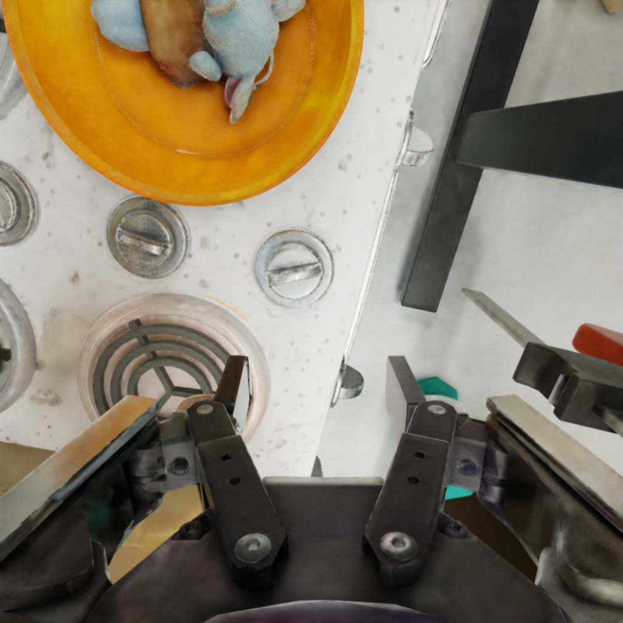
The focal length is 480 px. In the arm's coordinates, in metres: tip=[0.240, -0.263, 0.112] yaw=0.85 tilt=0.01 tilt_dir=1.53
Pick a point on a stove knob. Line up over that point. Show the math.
Stove knob: pixel (288, 274)
Going straight down, the gripper lands at: (314, 279)
Gap right in the picture: about -0.016 m
Gap up in the picture: about 0.006 m
Picture right, in the arm's axes = (cos(yaw), sin(yaw)) = (cos(0.85), sin(0.85)) = (0.660, 0.751)
Picture up, in the arm's axes = (-sin(yaw), cos(yaw)) = (-0.751, 0.660)
Move = gap right * picture right + gap up * picture up = -0.016 * (0.660, 0.751) + 0.006 * (-0.751, 0.660) = (-0.015, -0.008) m
New position = tip + move = (0.240, -0.263) + (-0.015, -0.008) = (0.225, -0.271) m
Distance to move = sqrt((-0.015)^2 + (-0.008)^2) = 0.017 m
Lined up before the move (within 0.02 m)? 0.017 < 0.02, so yes
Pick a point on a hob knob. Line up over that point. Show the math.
Hob knob: pixel (135, 236)
Going straight down, the gripper lands at: (314, 279)
Gap right in the picture: about -0.107 m
Gap up in the picture: about 0.030 m
Picture right, in the arm's axes = (cos(yaw), sin(yaw)) = (cos(0.85), sin(0.85)) = (0.660, 0.751)
Picture up, in the arm's axes = (-sin(yaw), cos(yaw)) = (-0.751, 0.660)
Move = gap right * picture right + gap up * picture up = -0.107 * (0.660, 0.751) + 0.030 * (-0.751, 0.660) = (-0.093, -0.061) m
New position = tip + move = (0.240, -0.263) + (-0.093, -0.061) = (0.147, -0.324) m
Distance to move = sqrt((-0.093)^2 + (-0.061)^2) = 0.111 m
Lined up before the move (within 0.02 m)? 0.111 >= 0.02, so no
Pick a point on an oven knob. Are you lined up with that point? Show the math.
Oven knob: pixel (350, 385)
Going straight down, the gripper lands at: (314, 279)
Gap right in the picture: about 0.030 m
Gap up in the picture: about -0.101 m
Picture right, in the arm's axes = (cos(yaw), sin(yaw)) = (cos(0.85), sin(0.85)) = (0.660, 0.751)
Picture up, in the arm's axes = (-sin(yaw), cos(yaw)) = (-0.751, 0.660)
Move = gap right * picture right + gap up * picture up = 0.030 * (0.660, 0.751) + (-0.101) * (-0.751, 0.660) = (0.096, -0.044) m
New position = tip + move = (0.240, -0.263) + (0.096, -0.044) = (0.336, -0.307) m
Distance to move = sqrt(0.096^2 + (-0.044)^2) = 0.106 m
Lined up (within 0.02 m)? 0.106 >= 0.02, so no
